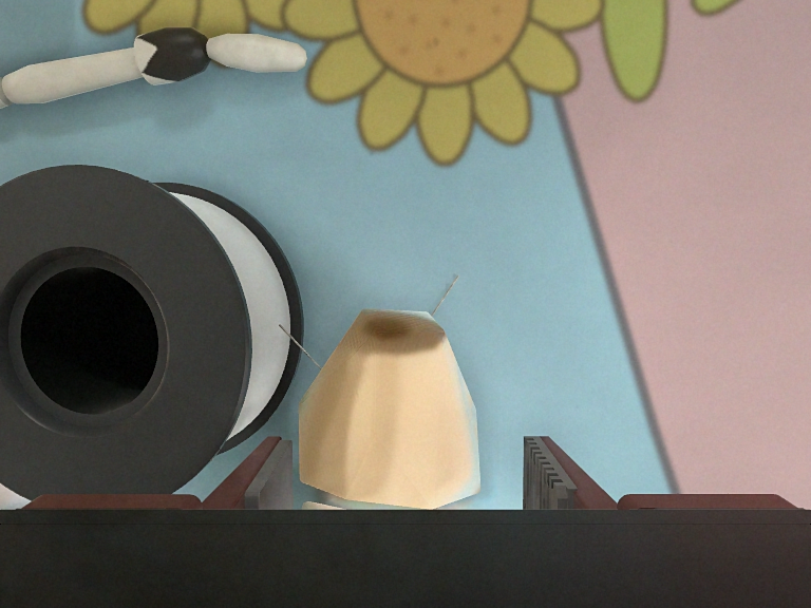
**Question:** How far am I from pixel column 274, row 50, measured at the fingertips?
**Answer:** It's 4.8 inches.

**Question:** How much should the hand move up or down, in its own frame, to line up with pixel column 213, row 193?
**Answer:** It's 2.9 inches up in the gripper's frame.

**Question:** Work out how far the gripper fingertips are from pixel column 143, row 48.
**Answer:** The fingertips are 5.4 inches from pixel column 143, row 48.

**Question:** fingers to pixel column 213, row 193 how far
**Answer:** About 3.9 inches.

